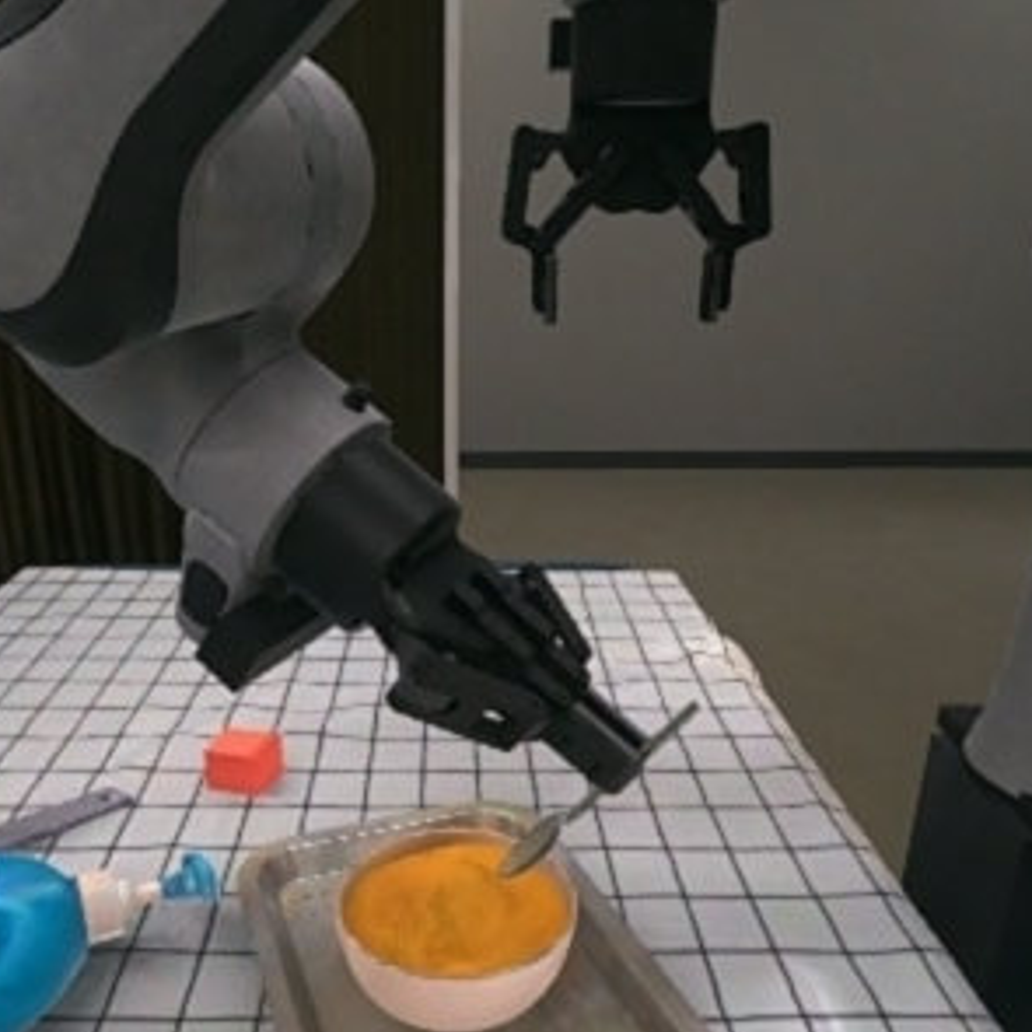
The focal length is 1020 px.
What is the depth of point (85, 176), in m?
0.29
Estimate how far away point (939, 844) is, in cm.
75.4
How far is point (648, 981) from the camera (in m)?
0.49
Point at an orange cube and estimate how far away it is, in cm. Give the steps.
Location: (239, 753)
Edges: (202, 756), (282, 766)
Apparent size = sqrt((282 - 202)^2 + (766 - 756)^2) = 81 px
Real size: about 5.3 cm
Distance = focal length * real size / apparent size = 1020 * 5.3 / 81 = 66.7 cm
